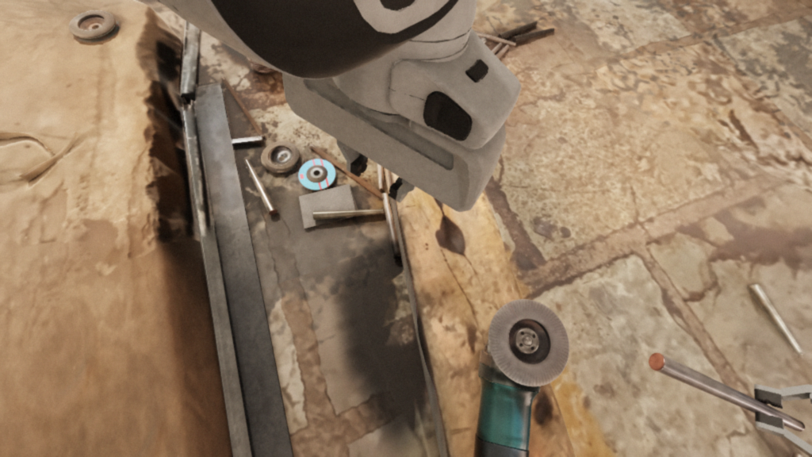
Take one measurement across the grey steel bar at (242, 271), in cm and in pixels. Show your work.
Physical size ≈ 6.8 cm
Edges: (222, 276), (257, 269)
Size in the image = √((257 − 222)² + (276 − 269)²) = 36 px
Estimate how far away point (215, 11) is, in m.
0.068
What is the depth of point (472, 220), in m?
0.513
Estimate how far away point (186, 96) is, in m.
0.699
